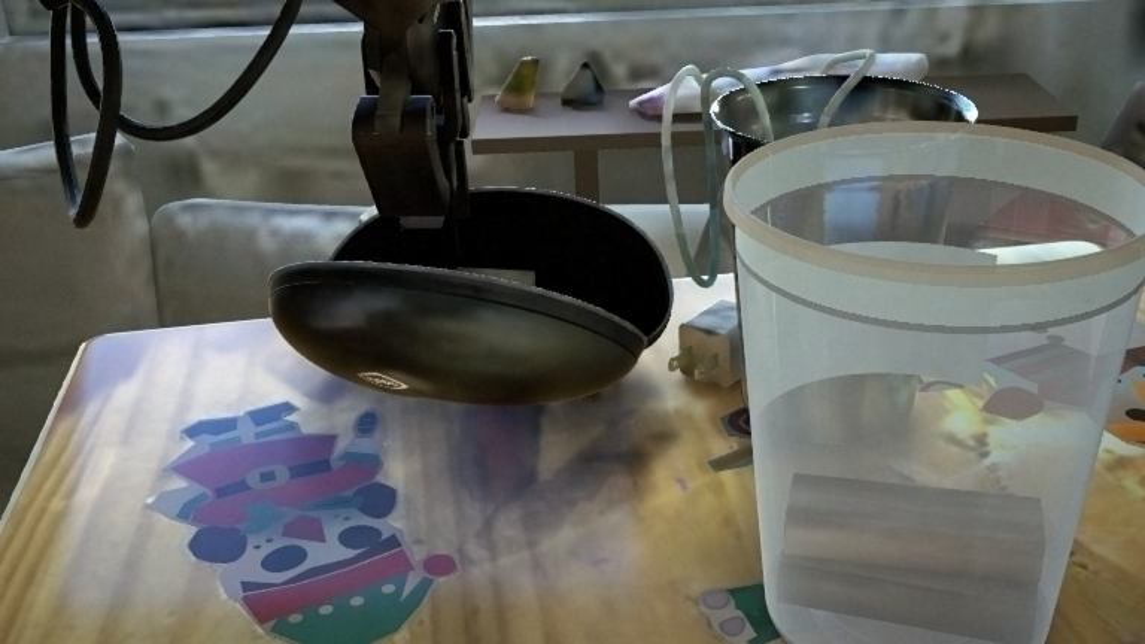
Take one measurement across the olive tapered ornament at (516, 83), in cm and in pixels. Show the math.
True size ≈ 7.8 cm
Opposite edges: (512, 108), (521, 59)
Apparent size = sqrt((521 - 512)^2 + (108 - 59)^2) = 50 px
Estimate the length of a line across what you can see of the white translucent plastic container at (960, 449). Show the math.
True size ≈ 9.4 cm
Opposite edges: (747, 382), (1117, 382)
Apparent size = 1117 - 747 = 370 px
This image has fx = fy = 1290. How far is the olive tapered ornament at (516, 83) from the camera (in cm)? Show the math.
Depth = focal length * true size / apparent size = 1290 * 7.8 / 50 = 201.2 cm
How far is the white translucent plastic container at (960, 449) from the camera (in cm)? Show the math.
Depth = focal length * true size / apparent size = 1290 * 9.4 / 370 = 32.8 cm
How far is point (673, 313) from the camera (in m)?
0.599
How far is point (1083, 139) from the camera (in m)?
2.179
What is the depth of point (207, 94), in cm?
214.7
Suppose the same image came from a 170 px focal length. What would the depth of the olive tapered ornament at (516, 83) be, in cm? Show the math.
Depth = focal length * true size / apparent size = 170 * 7.8 / 50 = 26.5 cm
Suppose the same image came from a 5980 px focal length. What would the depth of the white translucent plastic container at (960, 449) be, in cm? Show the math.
Depth = focal length * true size / apparent size = 5980 * 9.4 / 370 = 151.9 cm
